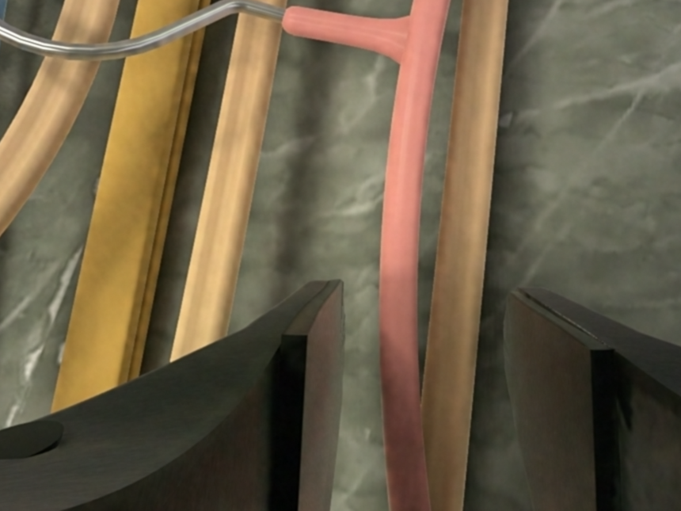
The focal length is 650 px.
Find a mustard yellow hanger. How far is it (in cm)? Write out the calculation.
Position in the image: (113, 264)
Edges: (92, 216), (155, 229)
Size in pixels = √((155 - 92)² + (229 - 216)²) = 64 px
Real size ≈ 1.3 cm
Distance from the camera = focal length × real size / size in pixels = 650 × 1.3 / 64 = 13.2 cm
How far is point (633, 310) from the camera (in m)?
0.124
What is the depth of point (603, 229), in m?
0.129
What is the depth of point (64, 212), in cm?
15.2
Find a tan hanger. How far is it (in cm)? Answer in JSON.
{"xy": [458, 228], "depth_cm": 11.7}
